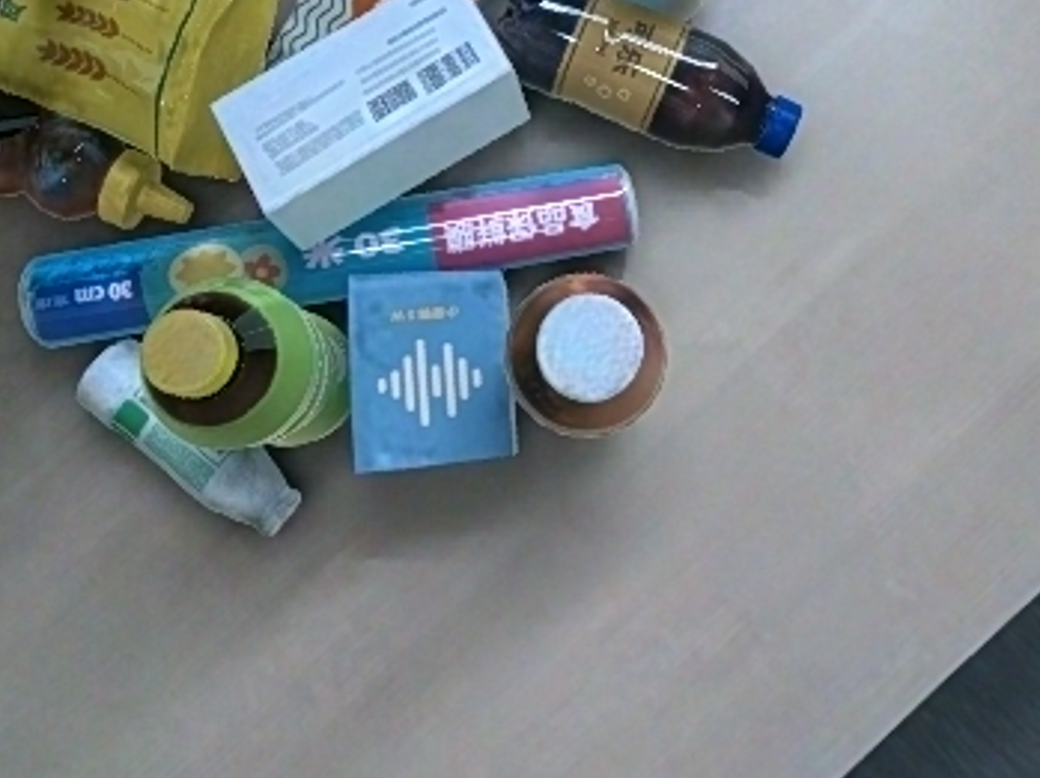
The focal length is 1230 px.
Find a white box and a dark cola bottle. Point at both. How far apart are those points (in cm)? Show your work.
White box: pixel (406, 73), depth ≈ 54.0 cm
Dark cola bottle: pixel (689, 78), depth ≈ 57.9 cm
Difference across the image ≈ 12.9 cm
Depth difference = 57.9 − 54.0 = 3.9 cm
Distance = √(difference across the image² + depth difference²) = √(12.9² + 3.9²) = 13.5 cm
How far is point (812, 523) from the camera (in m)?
0.601
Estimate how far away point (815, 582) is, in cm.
59.6
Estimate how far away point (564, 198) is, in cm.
58.6
